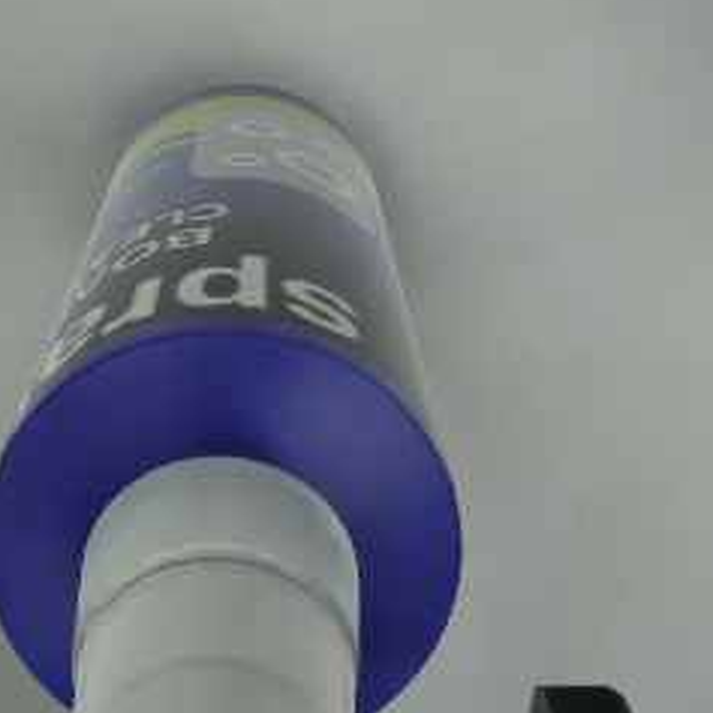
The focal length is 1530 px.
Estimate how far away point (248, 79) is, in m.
0.283
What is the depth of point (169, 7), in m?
0.280
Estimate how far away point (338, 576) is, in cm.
14.3
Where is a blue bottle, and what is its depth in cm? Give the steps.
Location: (209, 281)
Endpoints: (27, 388), (432, 413)
Apparent size = sqrt((432 - 27)^2 + (413 - 388)^2) = 406 px
Actual size: about 4.3 cm
Depth = focal length * actual size / apparent size = 1530 * 4.3 / 406 = 16.2 cm
